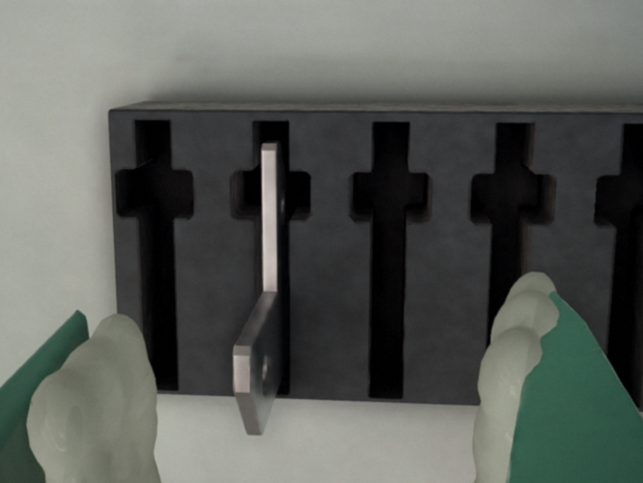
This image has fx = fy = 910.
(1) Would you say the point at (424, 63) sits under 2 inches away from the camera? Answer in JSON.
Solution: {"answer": false}
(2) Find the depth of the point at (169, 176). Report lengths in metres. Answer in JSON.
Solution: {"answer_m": 0.125}
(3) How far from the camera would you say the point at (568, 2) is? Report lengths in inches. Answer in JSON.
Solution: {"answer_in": 4.8}
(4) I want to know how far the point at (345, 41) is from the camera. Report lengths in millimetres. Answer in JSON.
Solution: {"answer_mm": 126}
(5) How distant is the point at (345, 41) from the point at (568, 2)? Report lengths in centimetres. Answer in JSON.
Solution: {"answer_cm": 3.0}
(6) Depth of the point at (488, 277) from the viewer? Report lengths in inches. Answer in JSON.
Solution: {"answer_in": 4.5}
